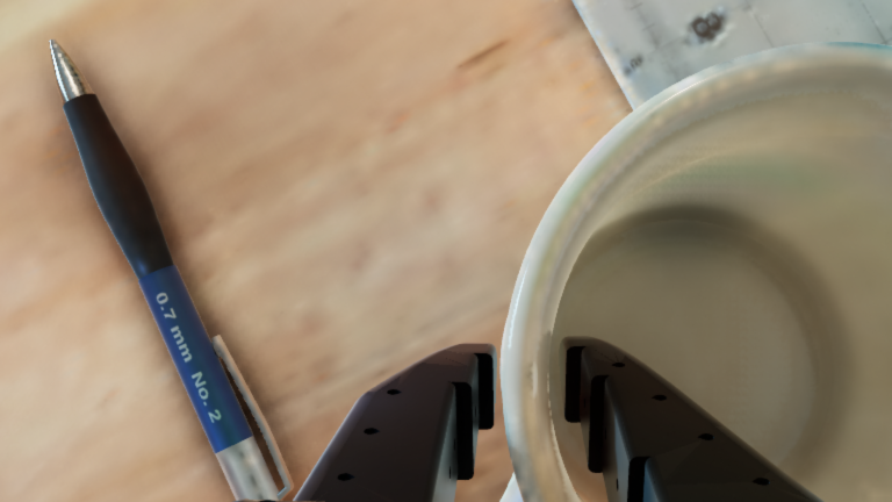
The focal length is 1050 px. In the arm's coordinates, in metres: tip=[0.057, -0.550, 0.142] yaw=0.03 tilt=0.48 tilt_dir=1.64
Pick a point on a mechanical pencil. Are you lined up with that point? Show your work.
Mechanical pencil: pixel (102, 166)
Where the gripper would land: (454, 346)
Error right in the image ≈ -0.086 m
Error up in the image ≈ 0.045 m
Image right, in the arm's axes = (cos(yaw), sin(yaw)) = (cos(0.03), sin(0.03)) = (1.000, 0.030)
Image up, in the arm's axes = (-sin(yaw), cos(yaw)) = (-0.030, 1.000)
Move = error right × image right + error up × image up = -0.086 × (1.000, 0.030) + 0.045 × (-0.030, 1.000) = (-0.087, 0.042) m
Target = tip + move = (0.057, -0.550) + (-0.087, 0.042) = (-0.030, -0.508) m
Distance to move = √((-0.087)² + 0.042²) = 0.097 m
Lined up (within 0.02 m)? 0.097 ≥ 0.02, so no
